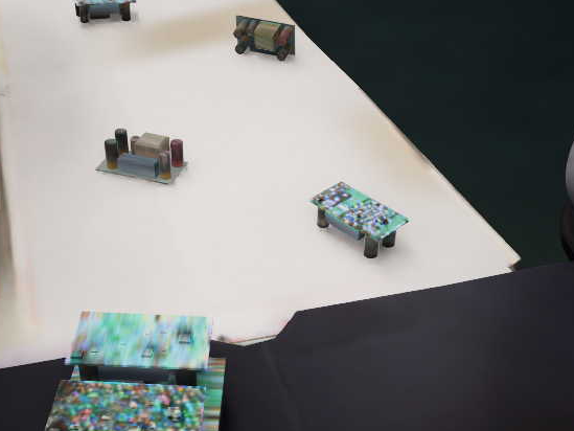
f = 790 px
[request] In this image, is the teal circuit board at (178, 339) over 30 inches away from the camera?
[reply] no
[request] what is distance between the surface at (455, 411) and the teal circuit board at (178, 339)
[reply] 5.6 inches
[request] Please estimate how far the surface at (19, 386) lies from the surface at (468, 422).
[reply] 8.7 inches
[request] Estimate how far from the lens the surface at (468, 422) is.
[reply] 15.1 inches
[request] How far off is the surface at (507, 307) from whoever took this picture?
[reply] 17.8 inches
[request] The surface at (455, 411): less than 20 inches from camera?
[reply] yes
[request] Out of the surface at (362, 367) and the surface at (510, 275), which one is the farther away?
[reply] the surface at (510, 275)
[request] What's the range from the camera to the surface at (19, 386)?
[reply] 15.3 inches
